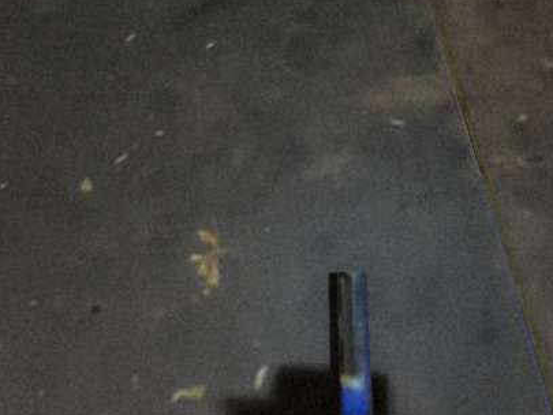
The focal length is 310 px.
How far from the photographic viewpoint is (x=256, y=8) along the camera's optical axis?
0.528ft

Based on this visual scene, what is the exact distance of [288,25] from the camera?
0.155 metres

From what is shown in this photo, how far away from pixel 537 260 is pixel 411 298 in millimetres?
64

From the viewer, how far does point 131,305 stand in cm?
13.6

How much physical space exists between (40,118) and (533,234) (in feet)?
0.777

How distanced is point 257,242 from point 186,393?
6.1 centimetres

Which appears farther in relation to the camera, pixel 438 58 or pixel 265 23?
pixel 265 23

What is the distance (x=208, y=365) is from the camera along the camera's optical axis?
12.5 centimetres

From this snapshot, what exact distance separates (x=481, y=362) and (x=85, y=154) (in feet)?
0.621

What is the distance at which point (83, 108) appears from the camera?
0.533ft

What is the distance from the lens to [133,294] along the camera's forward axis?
13.7cm

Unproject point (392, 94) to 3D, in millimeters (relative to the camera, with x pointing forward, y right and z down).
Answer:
(137, 56, -54)

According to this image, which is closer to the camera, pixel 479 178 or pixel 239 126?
pixel 479 178

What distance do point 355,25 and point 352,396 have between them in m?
0.160

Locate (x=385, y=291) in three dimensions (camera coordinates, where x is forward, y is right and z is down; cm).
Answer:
(11.8, 4.5, 3.3)

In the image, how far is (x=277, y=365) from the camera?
0.394 ft

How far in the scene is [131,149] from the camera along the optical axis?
153 mm

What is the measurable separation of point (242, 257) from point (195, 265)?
19 millimetres

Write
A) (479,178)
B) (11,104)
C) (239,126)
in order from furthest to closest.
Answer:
(11,104) → (239,126) → (479,178)

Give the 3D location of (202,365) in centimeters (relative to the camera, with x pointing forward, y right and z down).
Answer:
(12.5, -2.6, 6.0)

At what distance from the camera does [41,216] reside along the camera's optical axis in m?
0.152

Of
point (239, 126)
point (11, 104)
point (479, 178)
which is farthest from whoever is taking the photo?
point (11, 104)

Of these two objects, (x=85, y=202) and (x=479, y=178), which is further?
(x=85, y=202)
